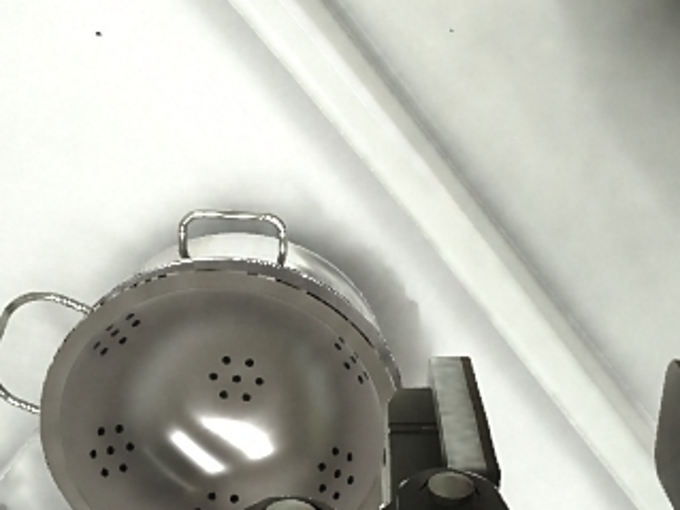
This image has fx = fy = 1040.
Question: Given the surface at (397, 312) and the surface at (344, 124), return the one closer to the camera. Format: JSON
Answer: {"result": "surface at (344, 124)"}

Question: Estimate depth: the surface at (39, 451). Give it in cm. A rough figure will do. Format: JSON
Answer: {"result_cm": 33}

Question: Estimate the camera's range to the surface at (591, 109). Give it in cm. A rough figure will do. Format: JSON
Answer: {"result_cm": 29}

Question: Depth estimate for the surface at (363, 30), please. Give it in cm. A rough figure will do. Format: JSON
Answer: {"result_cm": 29}

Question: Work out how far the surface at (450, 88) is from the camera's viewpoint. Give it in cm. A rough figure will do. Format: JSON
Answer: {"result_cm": 29}

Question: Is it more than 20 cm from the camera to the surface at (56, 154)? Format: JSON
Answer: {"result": true}

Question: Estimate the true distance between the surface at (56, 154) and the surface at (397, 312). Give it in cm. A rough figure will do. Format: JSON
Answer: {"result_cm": 11}

